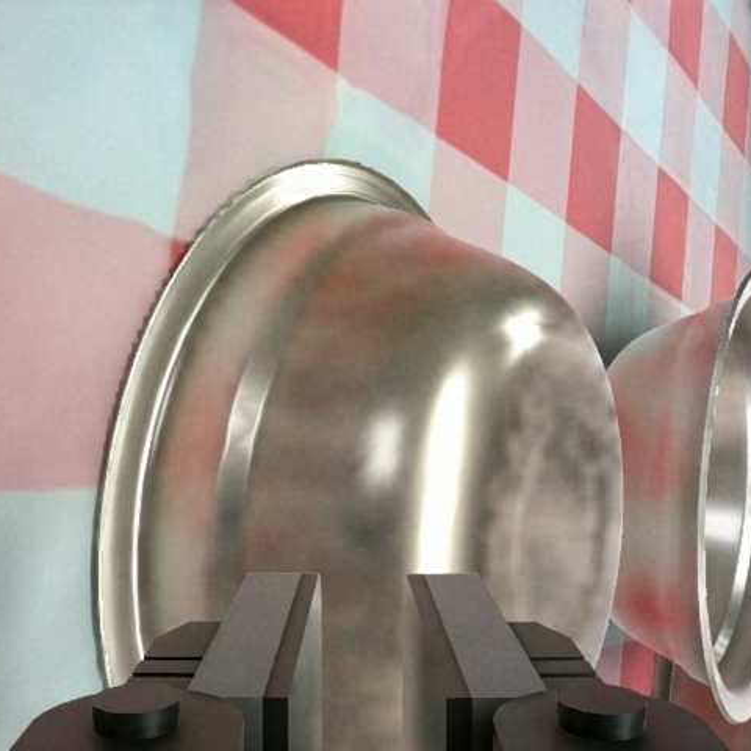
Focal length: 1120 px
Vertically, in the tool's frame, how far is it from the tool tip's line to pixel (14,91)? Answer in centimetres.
6.4 up
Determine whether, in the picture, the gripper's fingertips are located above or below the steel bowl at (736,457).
below
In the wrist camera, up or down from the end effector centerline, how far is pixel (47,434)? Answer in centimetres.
1.8 up
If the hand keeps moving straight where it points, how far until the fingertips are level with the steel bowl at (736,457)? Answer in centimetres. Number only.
28.4
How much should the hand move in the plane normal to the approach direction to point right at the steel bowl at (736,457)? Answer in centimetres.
13.0 to the right, 1.5 down
